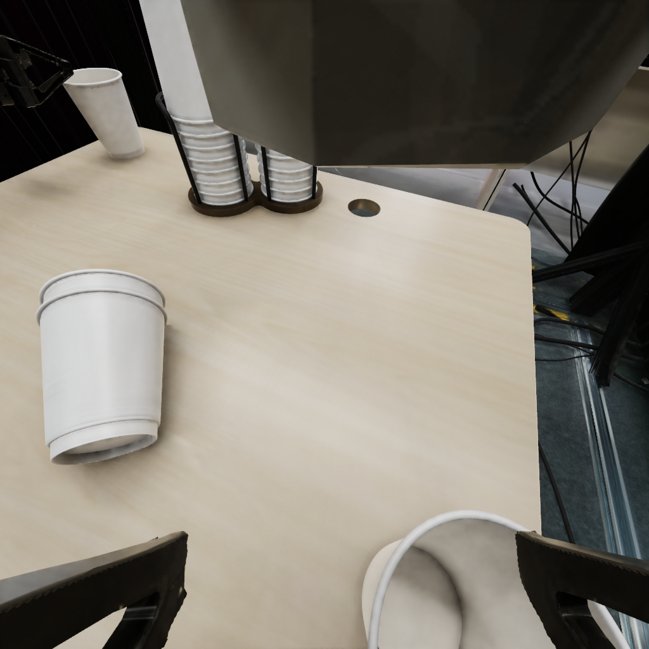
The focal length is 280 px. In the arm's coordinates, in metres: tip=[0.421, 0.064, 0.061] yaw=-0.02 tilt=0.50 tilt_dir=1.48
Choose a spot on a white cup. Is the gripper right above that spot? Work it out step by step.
White cup: at (109, 381)
Spot straight below the gripper: (327, 539)
Gap right in the picture ~ -0.151 m
Gap up in the picture ~ 0.087 m
Picture right, in the arm's axes = (cos(yaw), sin(yaw)) = (cos(-0.02), sin(-0.02)) = (1.000, -0.020)
Picture up, in the arm's axes = (-sin(yaw), cos(yaw)) = (0.020, 1.000)
Move = gap right * picture right + gap up * picture up = -0.151 * (1.000, -0.020) + 0.087 * (0.020, 1.000) = (-0.149, 0.090) m
Goal = tip + move = (0.421, 0.064) + (-0.149, 0.090) = (0.272, 0.154) m
Distance to move = sqrt((-0.149)**2 + 0.090**2) = 0.174 m
Lined up (within 0.02 m)? 0.174 >= 0.02, so no
